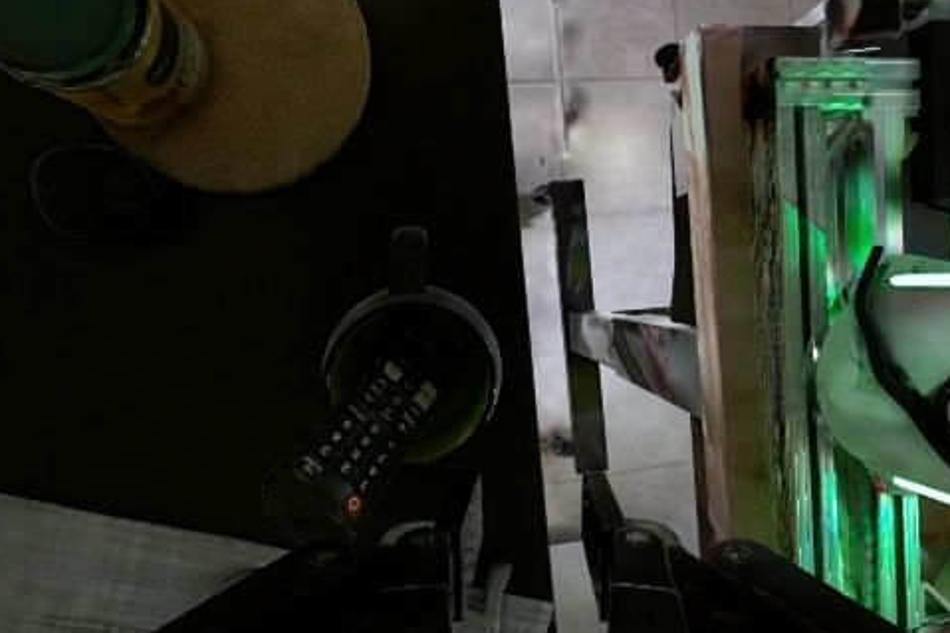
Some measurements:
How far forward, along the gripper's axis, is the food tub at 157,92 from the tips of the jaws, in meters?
0.147

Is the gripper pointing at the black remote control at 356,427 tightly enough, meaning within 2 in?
No

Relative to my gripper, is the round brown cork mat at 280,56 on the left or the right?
left

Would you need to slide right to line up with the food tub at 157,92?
No

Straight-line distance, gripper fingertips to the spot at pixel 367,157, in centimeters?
28.3

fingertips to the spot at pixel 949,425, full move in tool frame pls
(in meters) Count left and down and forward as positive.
(-0.243, 0.017, 0.133)

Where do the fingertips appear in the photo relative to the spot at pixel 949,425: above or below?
Below

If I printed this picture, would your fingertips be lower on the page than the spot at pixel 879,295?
Yes

